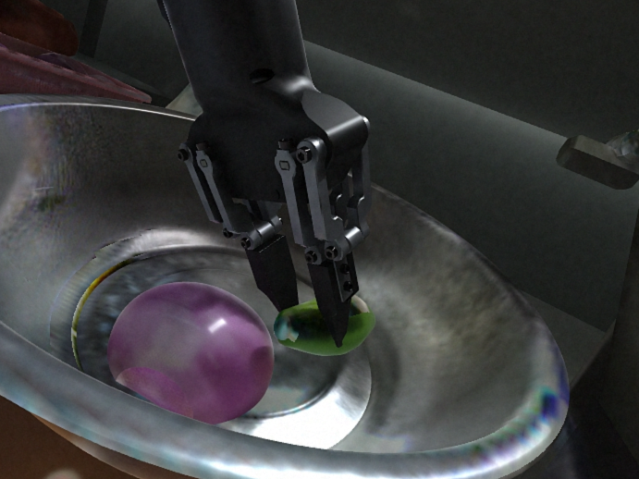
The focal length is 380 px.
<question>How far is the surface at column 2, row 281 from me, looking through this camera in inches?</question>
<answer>Around 7 in.</answer>
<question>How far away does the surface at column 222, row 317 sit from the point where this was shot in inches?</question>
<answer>Maybe 8 in.</answer>
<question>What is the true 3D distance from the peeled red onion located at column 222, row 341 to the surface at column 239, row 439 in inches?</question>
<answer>That's roughly 5 in.</answer>
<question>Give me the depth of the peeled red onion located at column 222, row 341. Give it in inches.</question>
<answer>The peeled red onion located at column 222, row 341 sits about 8 in away.</answer>
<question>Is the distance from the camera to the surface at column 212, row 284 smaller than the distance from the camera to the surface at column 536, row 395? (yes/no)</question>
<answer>no</answer>
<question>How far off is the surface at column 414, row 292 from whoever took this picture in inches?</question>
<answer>It's about 12 in away.</answer>
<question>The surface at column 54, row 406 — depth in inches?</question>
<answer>Close to 3 in.</answer>
